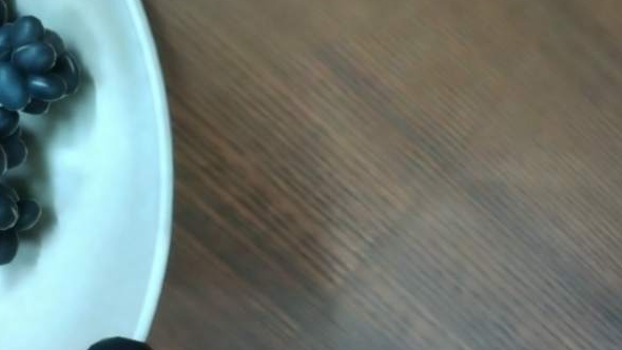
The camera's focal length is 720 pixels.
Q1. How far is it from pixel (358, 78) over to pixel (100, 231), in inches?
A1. That's roughly 3.8 inches.

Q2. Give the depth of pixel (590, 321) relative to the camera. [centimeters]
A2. Maybe 25.5 centimeters.

